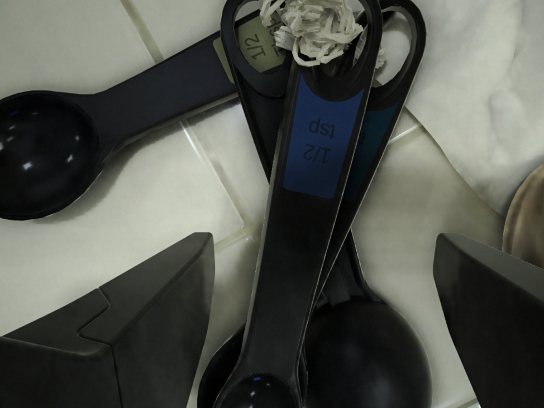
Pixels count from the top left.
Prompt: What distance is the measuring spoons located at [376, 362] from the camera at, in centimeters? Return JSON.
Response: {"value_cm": 13.8}

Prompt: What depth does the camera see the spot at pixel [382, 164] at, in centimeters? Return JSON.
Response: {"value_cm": 15.2}

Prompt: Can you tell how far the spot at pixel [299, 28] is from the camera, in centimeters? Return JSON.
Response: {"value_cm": 11.3}

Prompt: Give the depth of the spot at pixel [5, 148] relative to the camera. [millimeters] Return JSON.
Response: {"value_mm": 153}

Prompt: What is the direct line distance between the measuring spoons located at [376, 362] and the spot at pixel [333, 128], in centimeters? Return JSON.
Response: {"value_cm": 6.5}

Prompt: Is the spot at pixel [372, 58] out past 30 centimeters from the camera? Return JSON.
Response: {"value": false}

